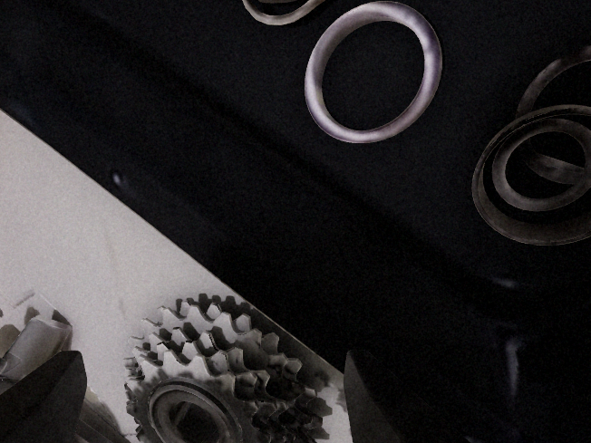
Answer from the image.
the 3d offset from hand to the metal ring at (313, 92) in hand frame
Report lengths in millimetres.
right by 27; up by 51; forward by 60
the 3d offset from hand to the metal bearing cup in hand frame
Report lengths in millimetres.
right by 71; up by 24; forward by 28
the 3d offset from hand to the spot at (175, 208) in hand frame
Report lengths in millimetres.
left by 15; up by 18; forward by 52
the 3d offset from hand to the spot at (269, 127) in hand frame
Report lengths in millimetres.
right by 15; up by 39; forward by 70
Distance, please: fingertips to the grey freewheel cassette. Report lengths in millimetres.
68
